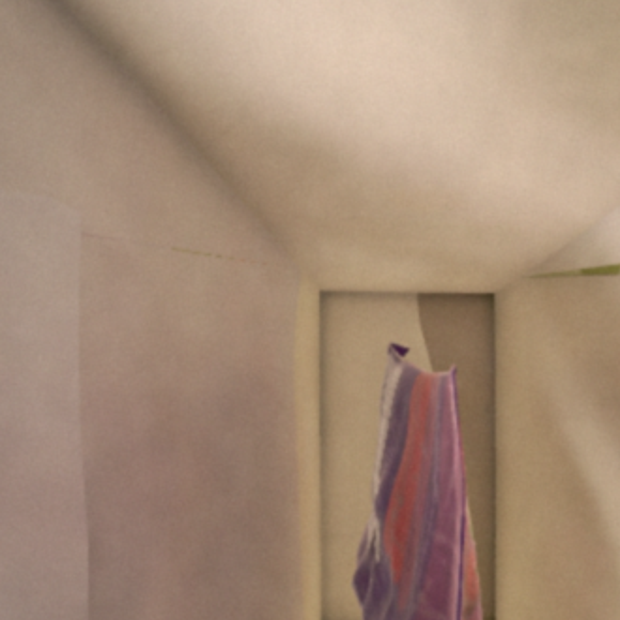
The image puts point (386, 515) at a depth of 11 cm.
Between point (200, 307) and point (23, 83), the one that comes first in depth is point (23, 83).
Measured from the camera, point (369, 248) is 19 cm away.
The distance between the camera and point (521, 179) comes out to 11 cm.
Between point (478, 615) and point (607, 543), the greater distance from the camera belongs to point (607, 543).
